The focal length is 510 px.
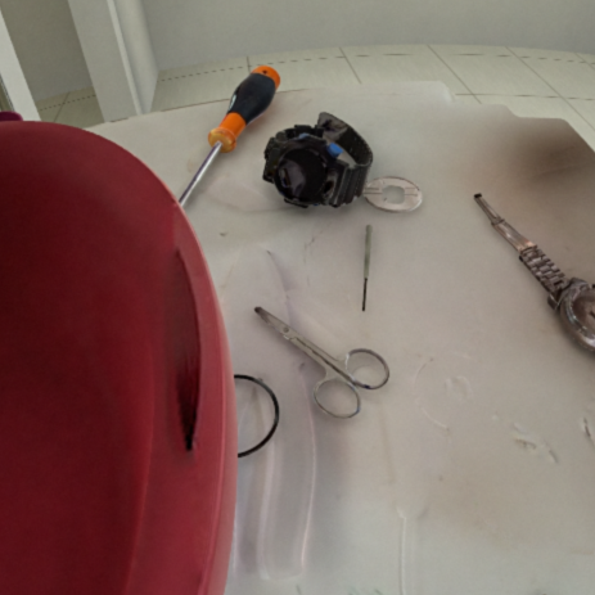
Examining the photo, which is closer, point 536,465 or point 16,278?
point 536,465

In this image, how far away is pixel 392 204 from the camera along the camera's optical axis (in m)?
0.344

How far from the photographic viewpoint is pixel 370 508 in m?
0.212

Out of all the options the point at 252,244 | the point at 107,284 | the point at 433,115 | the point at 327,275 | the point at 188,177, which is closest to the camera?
the point at 107,284

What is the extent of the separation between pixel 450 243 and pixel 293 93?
24.3 cm

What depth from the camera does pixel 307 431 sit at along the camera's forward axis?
239 mm

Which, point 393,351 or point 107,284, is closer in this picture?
point 107,284

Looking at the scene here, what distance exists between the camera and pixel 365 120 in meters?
0.428

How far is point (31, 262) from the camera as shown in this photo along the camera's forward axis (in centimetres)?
23.6

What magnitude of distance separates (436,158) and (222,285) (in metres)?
0.201

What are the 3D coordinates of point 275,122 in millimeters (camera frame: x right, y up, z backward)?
(-19, 153, -432)

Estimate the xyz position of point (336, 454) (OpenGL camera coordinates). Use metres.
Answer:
(0.018, -0.073, -0.230)

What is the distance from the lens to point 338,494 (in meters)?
0.217

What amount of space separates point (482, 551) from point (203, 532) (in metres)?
0.160

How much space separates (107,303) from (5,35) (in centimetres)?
83.2

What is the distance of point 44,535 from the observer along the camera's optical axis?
0.202 metres

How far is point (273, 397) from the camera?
0.818 ft

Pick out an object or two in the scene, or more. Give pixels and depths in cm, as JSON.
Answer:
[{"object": "small steel scissors", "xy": [289, 336], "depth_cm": 27.3}, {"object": "black sport watch", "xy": [302, 183], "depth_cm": 33.2}]
